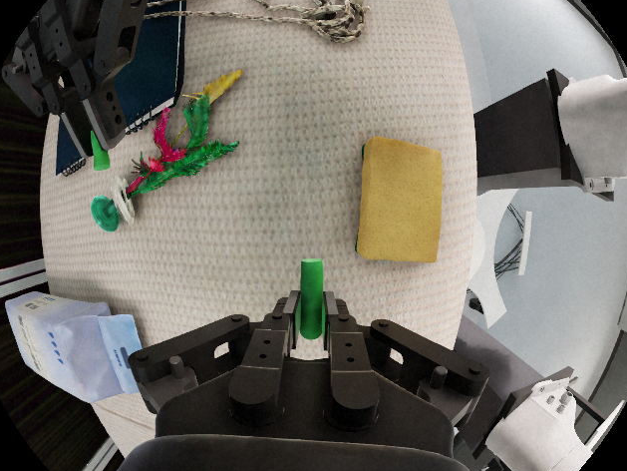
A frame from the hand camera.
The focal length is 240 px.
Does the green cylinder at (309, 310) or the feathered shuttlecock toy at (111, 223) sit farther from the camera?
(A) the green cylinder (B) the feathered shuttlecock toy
B

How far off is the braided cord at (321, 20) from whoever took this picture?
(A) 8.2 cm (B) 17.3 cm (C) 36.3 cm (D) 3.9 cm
B

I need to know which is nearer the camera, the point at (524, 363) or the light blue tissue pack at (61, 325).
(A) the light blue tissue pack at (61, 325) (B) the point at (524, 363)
A

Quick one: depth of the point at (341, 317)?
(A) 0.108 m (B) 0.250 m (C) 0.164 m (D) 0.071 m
A

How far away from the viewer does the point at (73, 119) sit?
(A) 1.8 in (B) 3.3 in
B

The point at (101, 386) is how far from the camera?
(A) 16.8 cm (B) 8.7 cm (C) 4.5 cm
A

